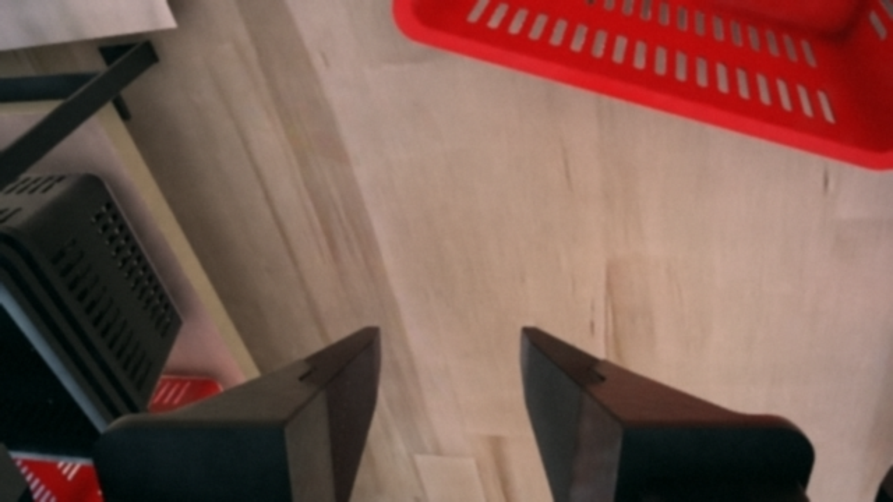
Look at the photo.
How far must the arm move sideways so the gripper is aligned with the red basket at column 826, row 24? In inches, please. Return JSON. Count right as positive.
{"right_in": 5.0}

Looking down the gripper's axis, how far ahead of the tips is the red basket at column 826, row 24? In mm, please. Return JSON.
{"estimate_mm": 99}

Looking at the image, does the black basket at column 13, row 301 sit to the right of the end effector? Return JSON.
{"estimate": false}

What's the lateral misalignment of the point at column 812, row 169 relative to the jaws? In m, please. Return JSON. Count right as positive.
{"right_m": 0.142}

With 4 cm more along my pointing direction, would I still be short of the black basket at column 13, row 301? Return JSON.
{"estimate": true}

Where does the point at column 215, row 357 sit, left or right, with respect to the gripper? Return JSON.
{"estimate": "left"}

